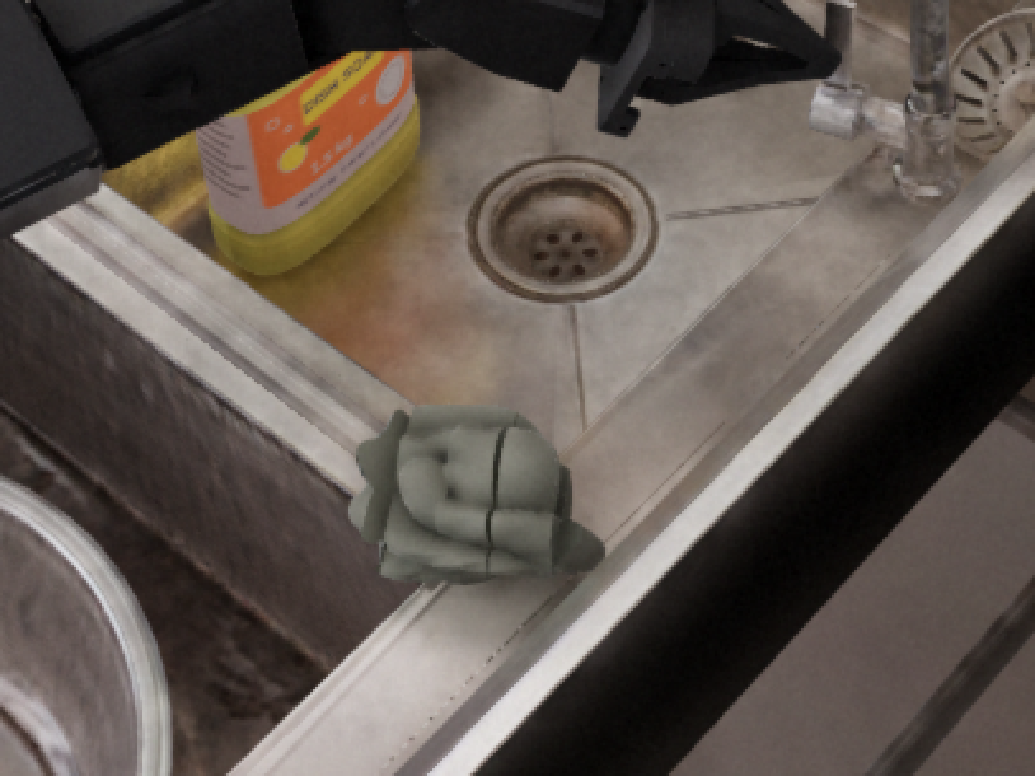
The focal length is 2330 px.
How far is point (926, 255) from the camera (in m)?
0.923
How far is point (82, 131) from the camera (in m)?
0.945
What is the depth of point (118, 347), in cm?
114.3
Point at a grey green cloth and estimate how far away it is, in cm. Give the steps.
Location: (441, 517)
Endpoints: (356, 494), (571, 494)
Size in pixels = 571 - 356 = 215 px
Real size ~ 9.2 cm
Depth = focal length * real size / size in pixels = 2330 * 9.2 / 215 = 99.7 cm
